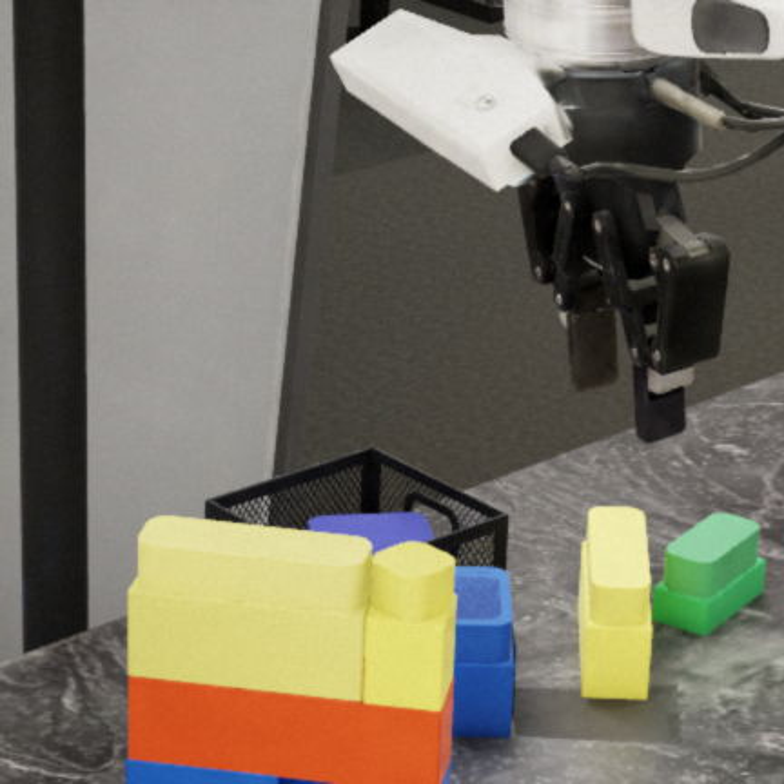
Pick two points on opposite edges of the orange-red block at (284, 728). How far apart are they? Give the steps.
Real span: about 13.1 cm
Edges: (129, 728), (451, 730)
Span in pixels = sqrt((451 - 129)^2 + (730 - 728)^2) = 322 px
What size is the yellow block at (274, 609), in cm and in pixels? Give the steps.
Real span: about 9.6 cm
Edges: (127, 593), (366, 619)
Span in pixels = sqrt((366 - 127)^2 + (619 - 593)^2) = 240 px
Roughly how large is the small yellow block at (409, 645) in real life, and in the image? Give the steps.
Real span: about 6.6 cm
Edges: (406, 707), (415, 541)
Span in pixels = sqrt((415 - 406)^2 + (707 - 541)^2) = 166 px
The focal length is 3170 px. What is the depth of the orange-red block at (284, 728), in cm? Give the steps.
Distance from the camera = focal length * real span / span in pixels = 3170 * 13.1 / 322 = 129.0 cm
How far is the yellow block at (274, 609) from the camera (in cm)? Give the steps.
Distance from the camera = focal length * real span / span in pixels = 3170 * 9.6 / 240 = 126.8 cm
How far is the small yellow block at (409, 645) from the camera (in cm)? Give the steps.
Distance from the camera = focal length * real span / span in pixels = 3170 * 6.6 / 166 = 126.0 cm
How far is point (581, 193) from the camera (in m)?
1.358
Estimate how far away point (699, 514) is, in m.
1.720
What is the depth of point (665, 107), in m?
1.306
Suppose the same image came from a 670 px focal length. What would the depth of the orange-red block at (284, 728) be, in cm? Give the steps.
Distance from the camera = focal length * real span / span in pixels = 670 * 13.1 / 322 = 27.3 cm
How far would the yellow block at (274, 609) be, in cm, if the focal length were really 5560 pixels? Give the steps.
Distance from the camera = focal length * real span / span in pixels = 5560 * 9.6 / 240 = 222.4 cm
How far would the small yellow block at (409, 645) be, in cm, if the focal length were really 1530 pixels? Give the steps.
Distance from the camera = focal length * real span / span in pixels = 1530 * 6.6 / 166 = 60.8 cm
